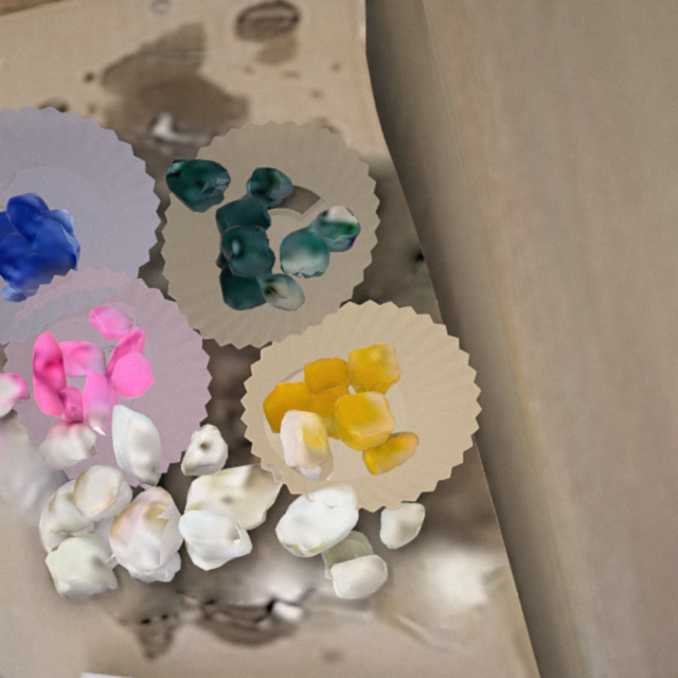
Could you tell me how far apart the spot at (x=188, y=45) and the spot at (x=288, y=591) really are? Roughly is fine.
It's about 20cm.
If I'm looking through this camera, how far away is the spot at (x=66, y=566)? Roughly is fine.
Estimated at 79cm.
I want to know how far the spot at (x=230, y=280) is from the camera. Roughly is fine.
81cm, roughly.
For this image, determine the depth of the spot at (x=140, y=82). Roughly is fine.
About 85cm.
